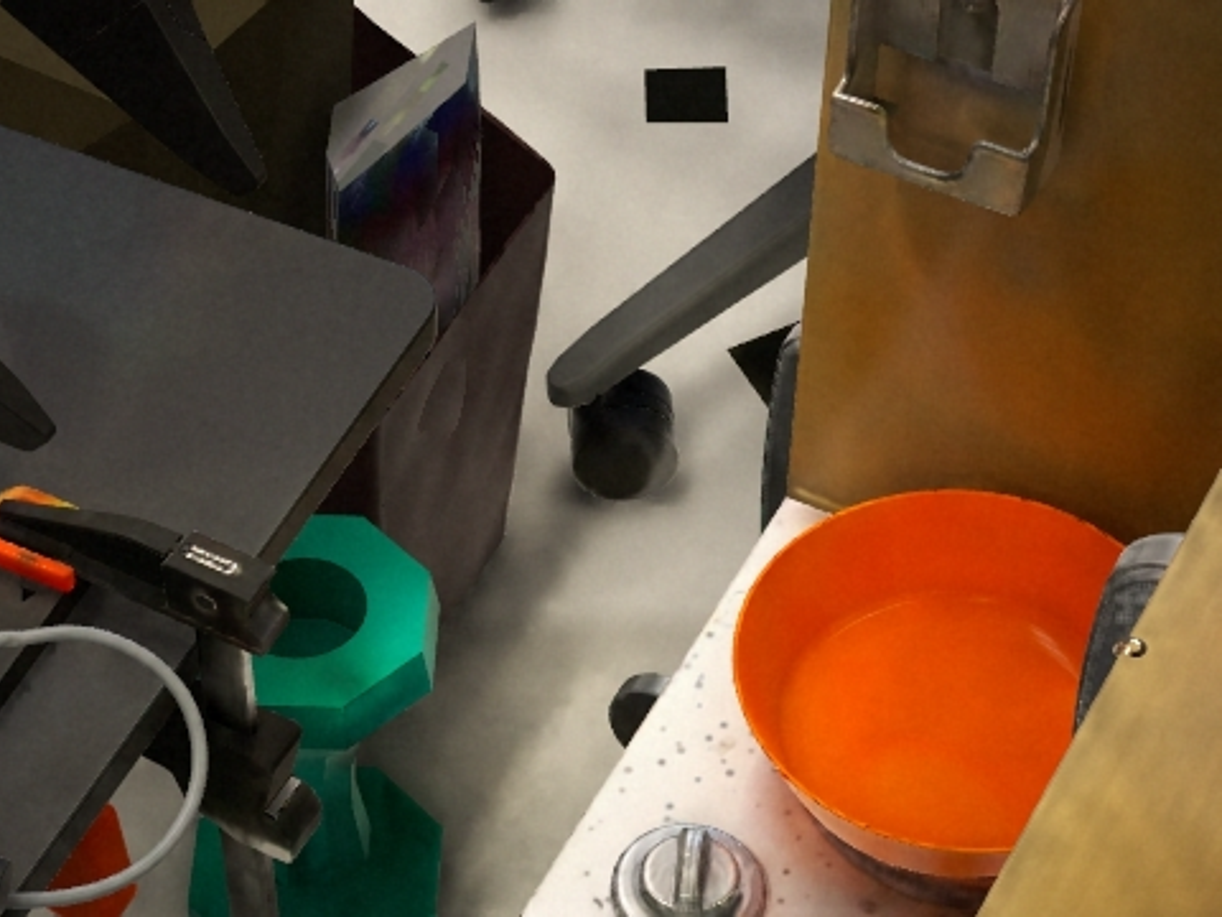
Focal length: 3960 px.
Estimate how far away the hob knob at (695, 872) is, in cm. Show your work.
True size ≈ 3.4 cm
Endpoints: (639, 872), (740, 872)
Size in pixels = 740 − 639 = 101 px
Depth = focal length × true size / size in pixels = 3960 × 3.4 / 101 = 133.3 cm
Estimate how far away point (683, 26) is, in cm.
249.5
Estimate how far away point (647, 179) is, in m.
2.403
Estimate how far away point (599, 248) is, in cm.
236.5
